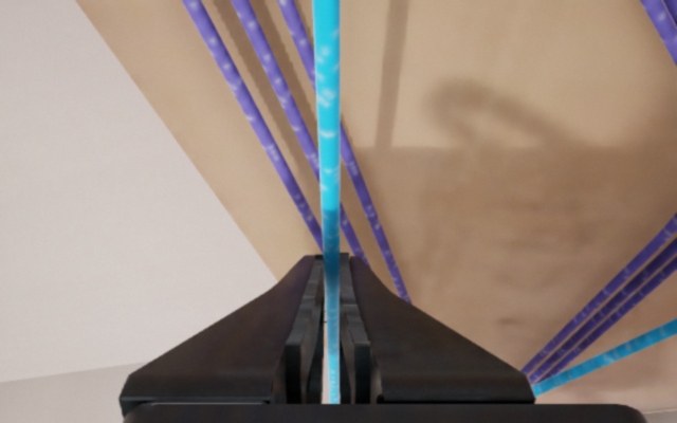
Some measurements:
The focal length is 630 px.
Roughly how far is the purple hanger located at 275,154 from the surface at 624,127 in the actual scene (mm)? Use a full sentence. -> The purple hanger located at 275,154 and the surface at 624,127 are 94 millimetres apart.
How far do you reckon the surface at 260,121 is from the surface at 300,75 (mm)? Use a full sentence. -> The segment joining the surface at 260,121 and the surface at 300,75 has a length of 15 millimetres.
hey which is further back, the surface at 367,276 or the surface at 624,127
Use a full sentence. -> Comparing the surface at 367,276 with the surface at 624,127, the object at greater depth is the surface at 624,127.
How far into the scene is the purple hanger located at 275,154, counting from the camera (mm)? Use a full sentence. -> The z-distance from the camera to the purple hanger located at 275,154 is 159 millimetres.
How far away from the viewer does the surface at 300,228 sit (mm)? Use a full sentence. -> The range from the camera to the surface at 300,228 is 204 millimetres.
